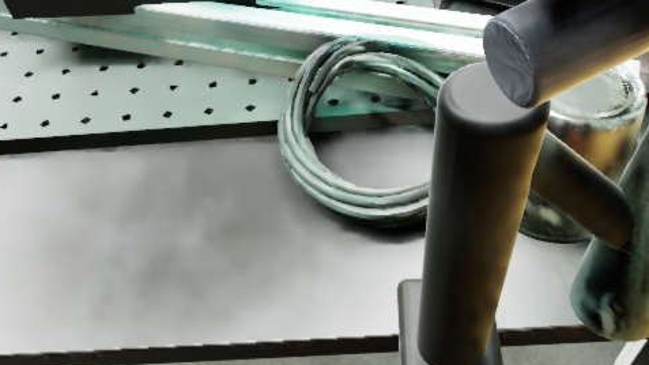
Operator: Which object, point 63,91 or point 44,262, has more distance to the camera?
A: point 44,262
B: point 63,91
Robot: B
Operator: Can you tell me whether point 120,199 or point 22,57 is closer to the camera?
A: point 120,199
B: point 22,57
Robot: A
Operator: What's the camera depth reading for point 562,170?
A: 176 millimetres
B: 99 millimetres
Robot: A
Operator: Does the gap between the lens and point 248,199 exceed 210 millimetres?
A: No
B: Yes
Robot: B
